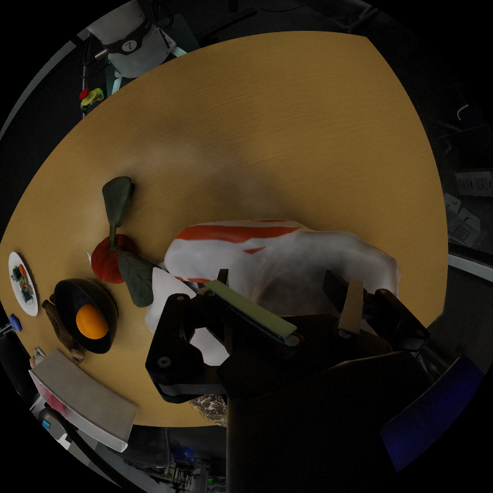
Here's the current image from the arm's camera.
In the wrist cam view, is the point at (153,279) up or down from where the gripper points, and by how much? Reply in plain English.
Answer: The point at (153,279) is 3.6 centimeters down.
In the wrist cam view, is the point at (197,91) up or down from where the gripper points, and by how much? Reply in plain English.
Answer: The point at (197,91) is 26.1 centimeters up.
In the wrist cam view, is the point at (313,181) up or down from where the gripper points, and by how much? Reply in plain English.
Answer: The point at (313,181) is 9.2 centimeters up.
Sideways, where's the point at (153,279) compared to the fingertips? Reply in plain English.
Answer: 15.1 centimeters to the left, approximately.
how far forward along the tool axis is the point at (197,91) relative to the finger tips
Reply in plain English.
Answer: Still 15.8 centimeters.
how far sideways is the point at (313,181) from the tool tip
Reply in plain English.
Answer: Looks like 8.7 centimeters to the right.
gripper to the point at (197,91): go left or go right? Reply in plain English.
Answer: Hmm, left.
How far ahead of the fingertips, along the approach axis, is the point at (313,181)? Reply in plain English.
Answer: 14.3 centimeters more.
